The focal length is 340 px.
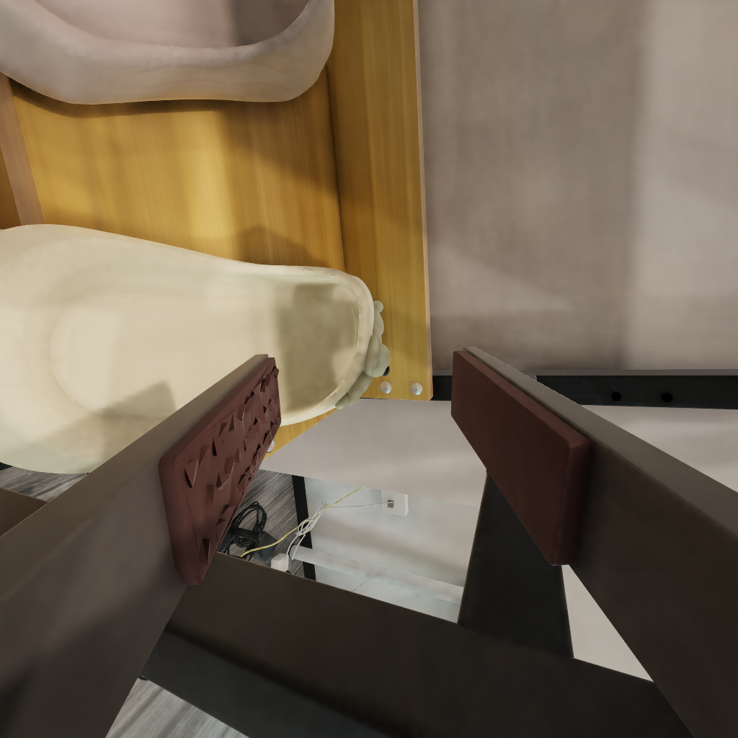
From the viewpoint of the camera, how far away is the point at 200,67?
0.479 feet

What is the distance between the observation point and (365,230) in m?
0.313

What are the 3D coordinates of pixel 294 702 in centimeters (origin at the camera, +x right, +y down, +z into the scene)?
(-1.5, 6.9, 7.2)

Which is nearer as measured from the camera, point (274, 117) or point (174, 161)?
point (174, 161)

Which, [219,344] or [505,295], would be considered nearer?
[219,344]

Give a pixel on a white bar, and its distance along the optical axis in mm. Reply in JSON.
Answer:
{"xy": [310, 555], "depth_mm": 1337}

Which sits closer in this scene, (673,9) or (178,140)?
(178,140)

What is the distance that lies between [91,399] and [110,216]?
0.079 meters

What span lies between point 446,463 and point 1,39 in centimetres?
40.3

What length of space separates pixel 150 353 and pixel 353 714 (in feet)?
0.414

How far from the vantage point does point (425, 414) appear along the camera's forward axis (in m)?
0.387

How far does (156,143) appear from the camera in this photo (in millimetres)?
158

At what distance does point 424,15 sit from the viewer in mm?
306

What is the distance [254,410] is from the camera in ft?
0.239

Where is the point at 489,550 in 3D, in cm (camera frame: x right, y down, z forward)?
(3.5, 5.3, 10.1)

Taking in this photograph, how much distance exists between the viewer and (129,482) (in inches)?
1.45

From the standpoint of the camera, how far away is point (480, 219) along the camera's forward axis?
1.060 feet

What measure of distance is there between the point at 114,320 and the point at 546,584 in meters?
0.156
